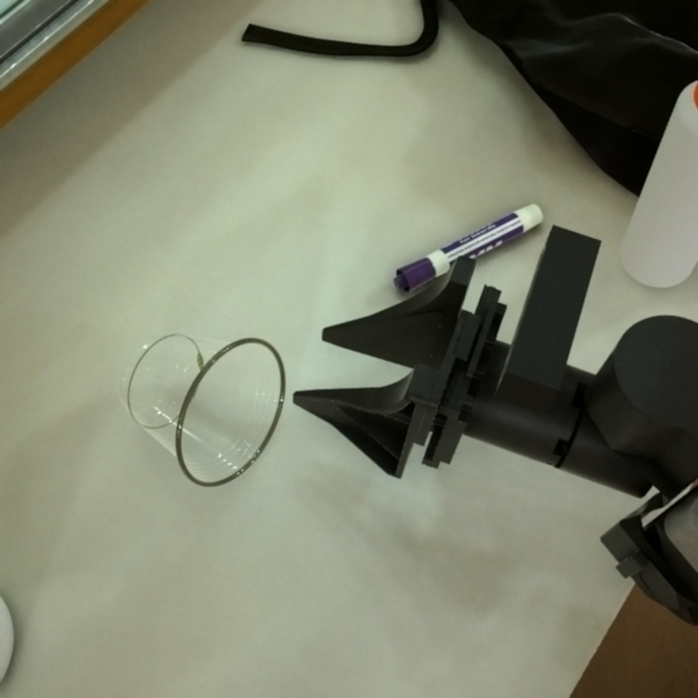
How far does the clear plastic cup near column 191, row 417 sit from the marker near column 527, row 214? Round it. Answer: 28 centimetres
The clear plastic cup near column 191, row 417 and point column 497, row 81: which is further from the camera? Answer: point column 497, row 81
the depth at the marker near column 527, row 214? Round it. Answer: 66 centimetres
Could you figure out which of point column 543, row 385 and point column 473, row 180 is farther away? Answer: point column 473, row 180
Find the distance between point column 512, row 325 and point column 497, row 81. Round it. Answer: 23 centimetres
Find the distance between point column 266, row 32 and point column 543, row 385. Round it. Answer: 49 centimetres
